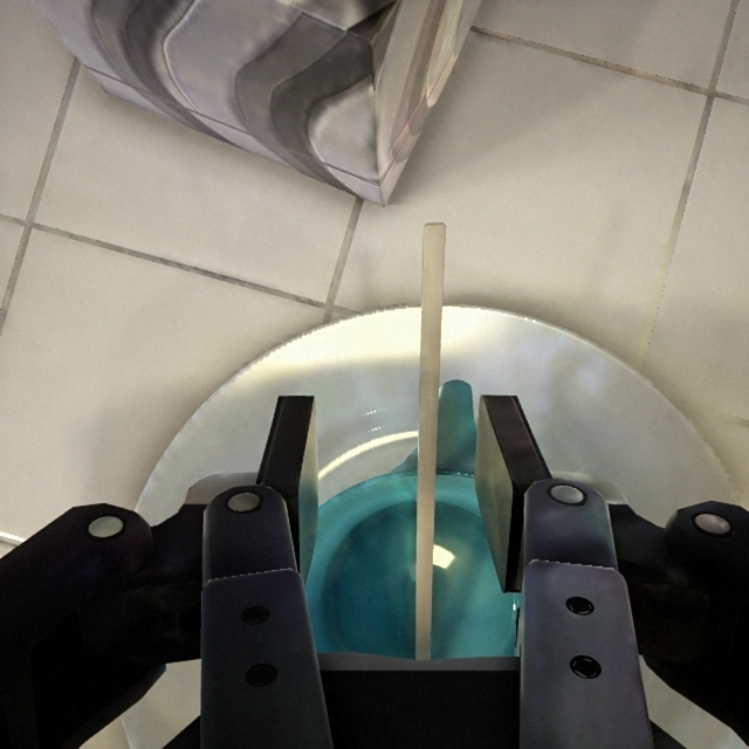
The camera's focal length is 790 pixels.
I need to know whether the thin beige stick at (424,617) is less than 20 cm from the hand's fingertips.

Yes.

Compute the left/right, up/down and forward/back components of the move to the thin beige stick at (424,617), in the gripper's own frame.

Right by 1.0 cm, then down by 8.3 cm, then forward by 4.4 cm.

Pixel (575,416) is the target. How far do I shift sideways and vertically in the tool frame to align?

Right by 6.2 cm, then down by 4.1 cm.

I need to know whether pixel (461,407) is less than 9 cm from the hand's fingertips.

Yes.

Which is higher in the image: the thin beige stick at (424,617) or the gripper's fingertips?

The gripper's fingertips.

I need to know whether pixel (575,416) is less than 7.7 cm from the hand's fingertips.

No.

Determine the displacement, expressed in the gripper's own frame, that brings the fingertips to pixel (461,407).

Right by 1.8 cm, then down by 1.4 cm, then forward by 4.3 cm.

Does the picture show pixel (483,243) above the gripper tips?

Yes.

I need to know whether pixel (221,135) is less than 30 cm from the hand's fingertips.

Yes.

